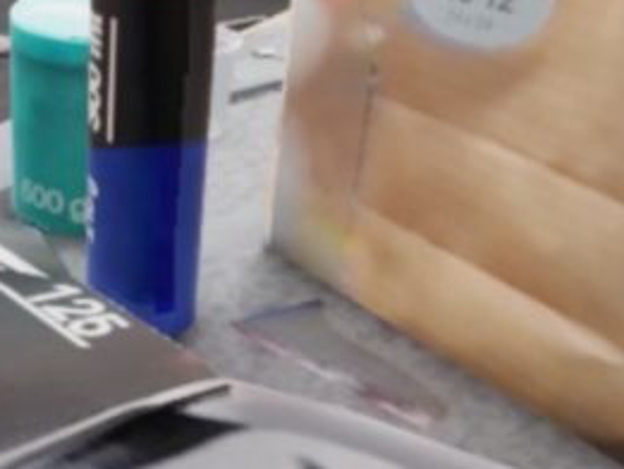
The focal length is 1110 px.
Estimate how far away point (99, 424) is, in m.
0.377
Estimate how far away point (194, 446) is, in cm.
38.9
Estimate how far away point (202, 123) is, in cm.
53.5
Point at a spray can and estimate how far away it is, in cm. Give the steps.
Position in the image: (142, 70)
Edge pixels: (88, 102), (210, 104)
Size in pixels = sqrt((210 - 88)**2 + (104 - 102)**2) = 122 px
True size ~ 5.9 cm
Distance from the camera = focal length * true size / size in pixels = 1110 * 5.9 / 122 = 53.7 cm
